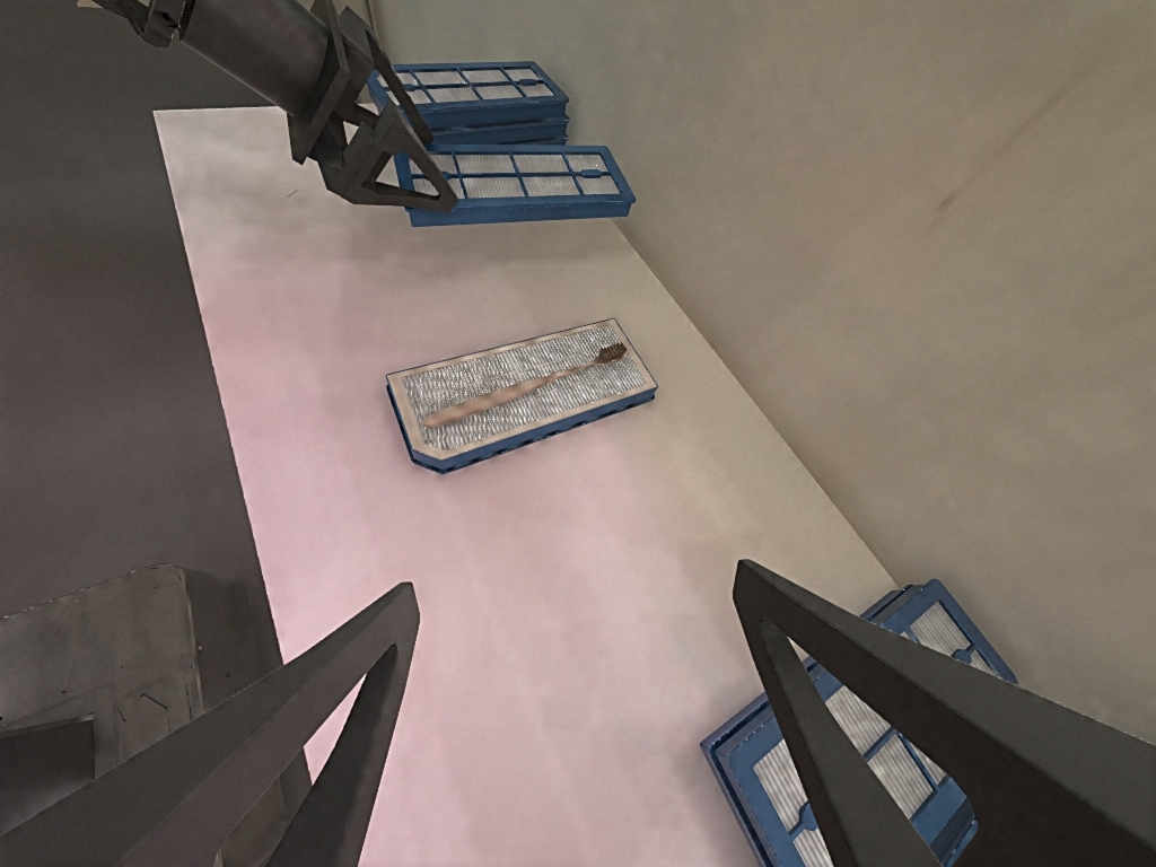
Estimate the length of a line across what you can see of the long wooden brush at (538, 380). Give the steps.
Physical size ~ 17.3 cm
Edges: (422, 424), (626, 348)
Size in pixels = sqrt((626 - 422)**2 + (424 - 348)**2) = 218 px
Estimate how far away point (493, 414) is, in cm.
29.3
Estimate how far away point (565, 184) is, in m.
0.37
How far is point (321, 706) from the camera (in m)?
0.07
